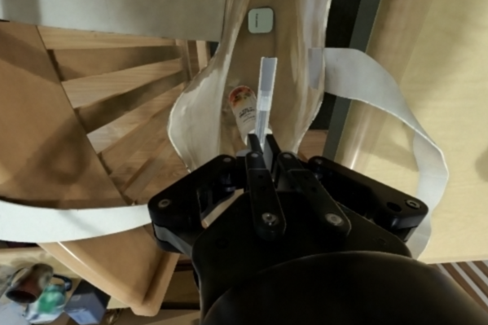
Input: Determine the physical width of the white case near 261,19. Give it in cm.
Output: 5.2 cm
Input: Is the pen near 262,125 farther from the camera than the white case near 261,19, or is it the other way around?
Output: the white case
